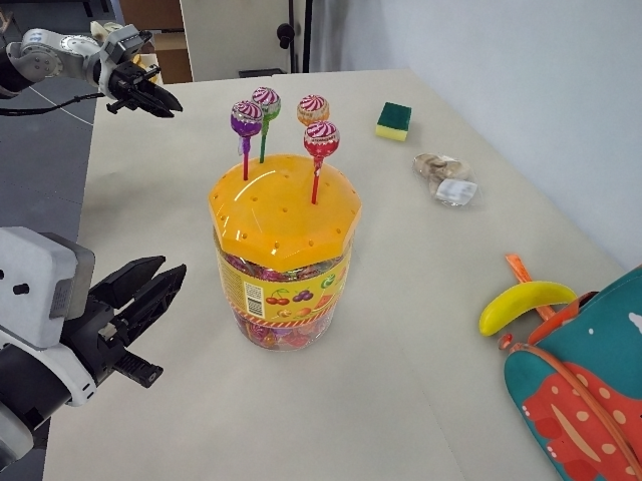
Q: I need the actual distance from the red lollipop near (318, 133) to the purple lollipop near (250, 122), not the on-screen one. (in centimeters) Roughly is fine.
A: They're about 6 centimeters apart.
Q: What's the camera-distance offset of the yellow banana near (521, 301) beyond the red lollipop near (318, 133) (centimeters)? Roughly is fine.
A: The yellow banana near (521, 301) is 23 centimeters farther back.
Q: Give the depth of the orange lollipop near (317, 105) relative to the camera. (in centimeters) Roughly is fine.
A: Approximately 32 centimeters.
Q: Is the purple lollipop near (250, 122) nearer to the camera than point (167, 204), or the other way round?
A: Should be the purple lollipop near (250, 122).
Q: Need depth of the green lollipop near (263, 93) from the camera. (in centimeters) Roughly is fine.
A: The camera is 32 centimeters from the green lollipop near (263, 93).
Q: Which sits further from the lens, point (410, 28) or point (53, 319)?
A: Farther: point (410, 28)
Q: Could you estimate how far point (347, 133) is from the camera (centimeters)? Roughly is fine.
A: I'd estimate 83 centimeters.
